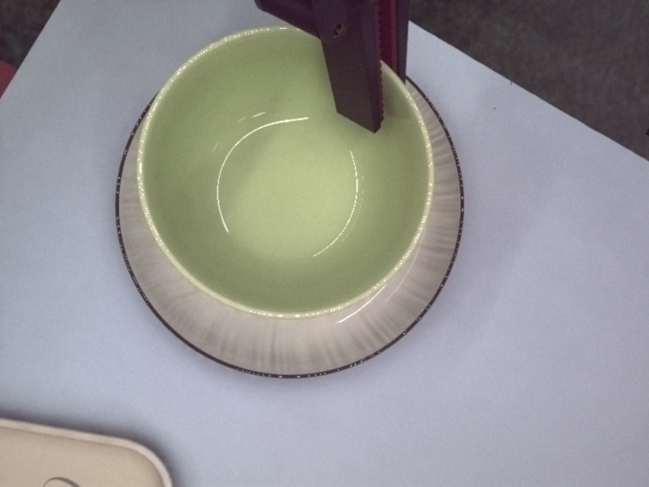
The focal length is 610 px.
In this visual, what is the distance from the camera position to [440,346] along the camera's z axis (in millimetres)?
355

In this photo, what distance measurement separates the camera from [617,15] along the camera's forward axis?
40.53 inches

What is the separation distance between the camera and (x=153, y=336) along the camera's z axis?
0.34 metres

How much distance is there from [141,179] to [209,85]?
57 mm

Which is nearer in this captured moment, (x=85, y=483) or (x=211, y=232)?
(x=211, y=232)

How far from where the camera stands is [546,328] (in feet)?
1.18

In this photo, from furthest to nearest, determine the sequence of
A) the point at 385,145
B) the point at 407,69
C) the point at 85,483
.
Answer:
the point at 407,69 → the point at 85,483 → the point at 385,145

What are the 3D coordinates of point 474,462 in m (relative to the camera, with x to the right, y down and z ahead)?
(0.086, 0.126, 0.352)

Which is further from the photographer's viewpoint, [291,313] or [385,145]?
[385,145]

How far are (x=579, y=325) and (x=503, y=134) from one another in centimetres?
12.2

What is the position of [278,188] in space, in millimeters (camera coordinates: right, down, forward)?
(-23, -28, 305)

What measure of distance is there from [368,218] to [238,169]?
0.07 metres

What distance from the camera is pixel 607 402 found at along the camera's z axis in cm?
36.1

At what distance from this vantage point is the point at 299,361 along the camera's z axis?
0.32 m

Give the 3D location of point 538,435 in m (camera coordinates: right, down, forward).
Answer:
(0.125, 0.112, 0.356)

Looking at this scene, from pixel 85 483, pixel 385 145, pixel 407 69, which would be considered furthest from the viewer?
pixel 407 69

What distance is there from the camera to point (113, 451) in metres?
0.34

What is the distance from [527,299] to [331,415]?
0.13m

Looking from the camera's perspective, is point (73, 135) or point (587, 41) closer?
point (73, 135)

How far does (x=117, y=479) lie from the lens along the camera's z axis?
0.33 m

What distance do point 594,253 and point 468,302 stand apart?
0.271ft

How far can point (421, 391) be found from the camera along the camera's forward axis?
1.157ft

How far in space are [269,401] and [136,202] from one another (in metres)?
0.13
